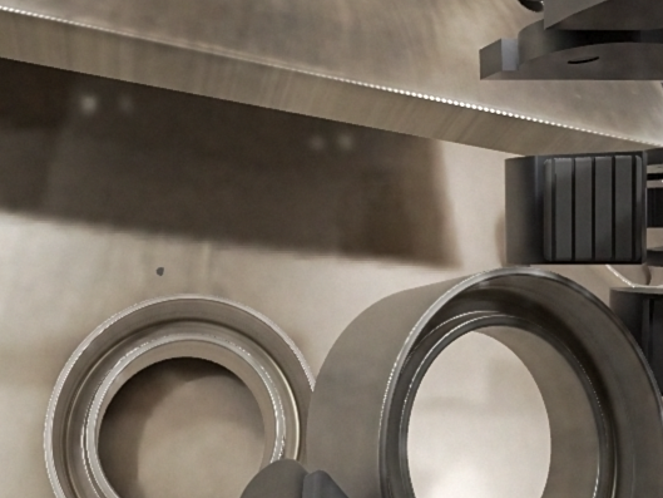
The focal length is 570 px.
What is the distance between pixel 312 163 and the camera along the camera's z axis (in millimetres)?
242

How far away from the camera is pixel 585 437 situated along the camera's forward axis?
0.13m

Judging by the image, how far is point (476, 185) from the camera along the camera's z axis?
0.877 feet

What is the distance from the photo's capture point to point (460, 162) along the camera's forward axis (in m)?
0.27

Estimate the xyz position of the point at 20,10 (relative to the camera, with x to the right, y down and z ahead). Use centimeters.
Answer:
(-7.1, -5.4, 12.4)

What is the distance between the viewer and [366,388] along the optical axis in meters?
0.10

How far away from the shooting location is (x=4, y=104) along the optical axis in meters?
0.21

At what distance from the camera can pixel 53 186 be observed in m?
0.20

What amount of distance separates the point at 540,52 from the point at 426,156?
0.21 meters

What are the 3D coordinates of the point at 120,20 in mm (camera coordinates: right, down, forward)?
(-51, -55, 133)

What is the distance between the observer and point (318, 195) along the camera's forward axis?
0.769 ft

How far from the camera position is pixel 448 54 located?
0.547ft

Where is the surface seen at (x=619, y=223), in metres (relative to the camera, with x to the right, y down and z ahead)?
(0.056, -0.005, 0.114)
